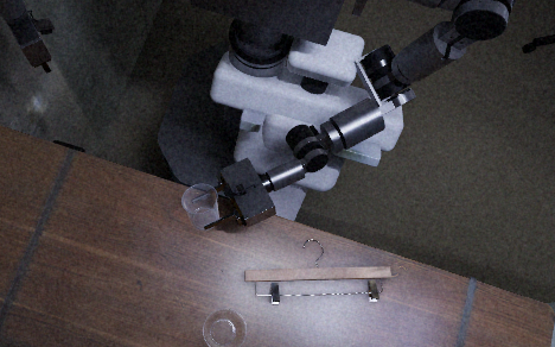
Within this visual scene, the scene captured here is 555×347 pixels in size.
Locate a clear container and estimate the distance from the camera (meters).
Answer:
[221, 327], 1.236 meters

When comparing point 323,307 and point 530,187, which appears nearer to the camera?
point 323,307

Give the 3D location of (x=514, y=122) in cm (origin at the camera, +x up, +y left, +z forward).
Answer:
(22.6, -106.8, 252.2)

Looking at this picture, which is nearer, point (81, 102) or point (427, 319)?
point (427, 319)

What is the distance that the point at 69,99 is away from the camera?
5.758 ft

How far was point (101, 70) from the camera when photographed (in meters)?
1.965

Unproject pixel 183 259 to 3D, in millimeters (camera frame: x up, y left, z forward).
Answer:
(-206, 226, 1275)

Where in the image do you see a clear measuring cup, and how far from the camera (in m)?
(197, 218), 1.175 m

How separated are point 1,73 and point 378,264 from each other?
104.2cm

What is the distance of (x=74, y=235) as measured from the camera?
49.53 inches

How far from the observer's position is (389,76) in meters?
1.274

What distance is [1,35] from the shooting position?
1255 mm

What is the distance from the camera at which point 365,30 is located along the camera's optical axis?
8.446 ft

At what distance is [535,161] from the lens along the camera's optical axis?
8.123 ft

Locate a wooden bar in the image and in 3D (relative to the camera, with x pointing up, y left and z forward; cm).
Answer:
(287,276), at (-24.5, -2.3, 128.3)

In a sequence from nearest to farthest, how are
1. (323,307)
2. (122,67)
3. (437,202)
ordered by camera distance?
(323,307) < (122,67) < (437,202)

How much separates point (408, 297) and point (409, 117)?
1298mm

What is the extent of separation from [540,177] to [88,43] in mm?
1962

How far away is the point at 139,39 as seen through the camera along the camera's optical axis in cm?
229.8

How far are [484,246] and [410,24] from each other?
108.0 cm
